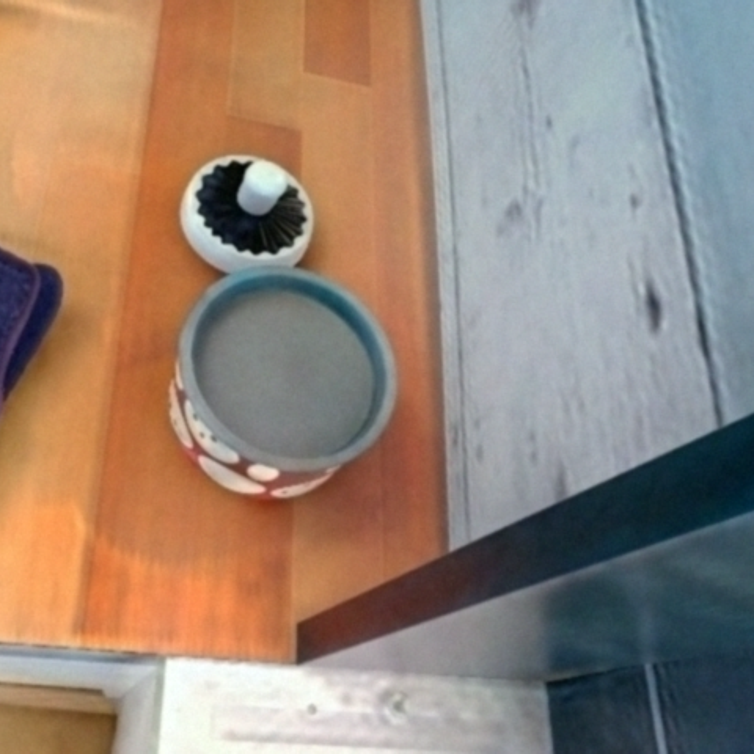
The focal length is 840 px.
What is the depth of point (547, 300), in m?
0.23
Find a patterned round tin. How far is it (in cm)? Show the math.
Location: (314, 354)
Opposite edges: (180, 448), (367, 308)
Span in the image = √((367 - 180)² + (448 - 308)²) = 234 px
Actual span ≈ 7.0 cm
Depth = focal length · actual span / span in the image = 840 · 7.0 / 234 = 25.1 cm
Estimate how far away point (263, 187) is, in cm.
27.1
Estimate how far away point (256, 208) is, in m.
0.28
